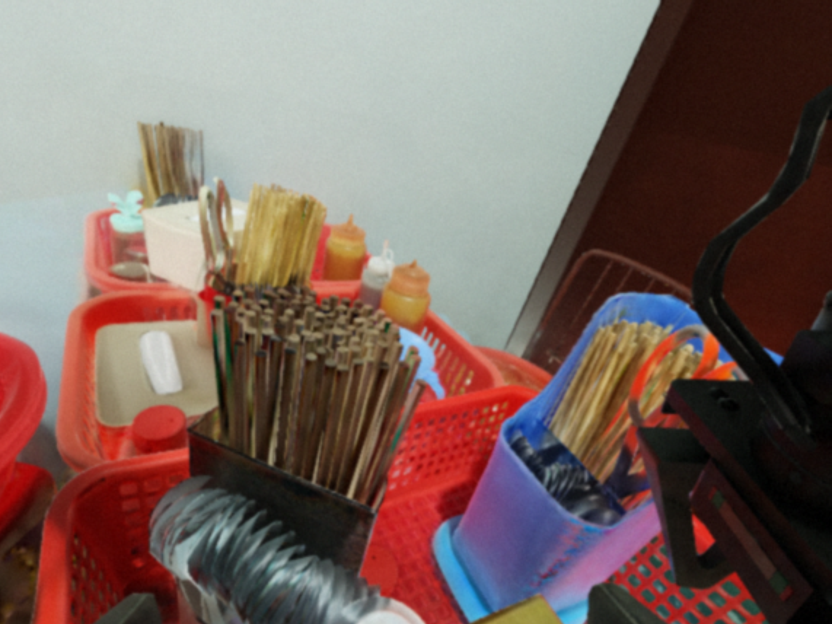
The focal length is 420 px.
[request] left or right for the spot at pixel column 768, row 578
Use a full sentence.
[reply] With the gripper as reference, the spot at pixel column 768, row 578 sits to the right.
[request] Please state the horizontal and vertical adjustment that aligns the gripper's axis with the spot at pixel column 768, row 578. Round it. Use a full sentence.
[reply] The sideways and vertical offset from the gripper's axis to the spot at pixel column 768, row 578 is 10 centimeters right and 1 centimeter down.
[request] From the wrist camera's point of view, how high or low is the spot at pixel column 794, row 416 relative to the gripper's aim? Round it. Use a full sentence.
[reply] Aligning the fingers with the spot at pixel column 794, row 416, as seen in the wrist camera, takes a vertical move of 3 centimeters up.
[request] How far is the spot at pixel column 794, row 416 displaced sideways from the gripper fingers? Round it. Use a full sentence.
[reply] I need to move sideways to line up with the spot at pixel column 794, row 416, and the move is 10 centimeters right.
